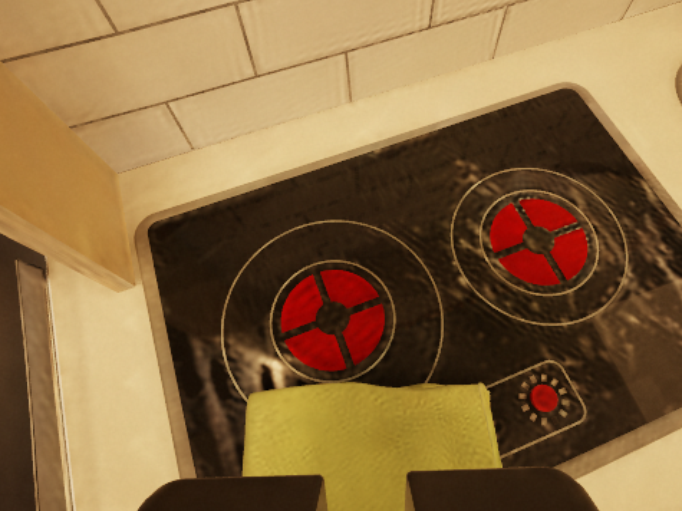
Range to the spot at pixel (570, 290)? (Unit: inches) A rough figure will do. 7 inches
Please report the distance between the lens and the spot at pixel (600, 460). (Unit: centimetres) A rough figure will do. 15 centimetres
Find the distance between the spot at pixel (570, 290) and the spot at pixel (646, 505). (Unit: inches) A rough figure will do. 4 inches
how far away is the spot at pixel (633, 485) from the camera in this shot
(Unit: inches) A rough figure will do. 6 inches
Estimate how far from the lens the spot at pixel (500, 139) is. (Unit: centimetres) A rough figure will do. 23 centimetres
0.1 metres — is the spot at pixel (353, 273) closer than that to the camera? no
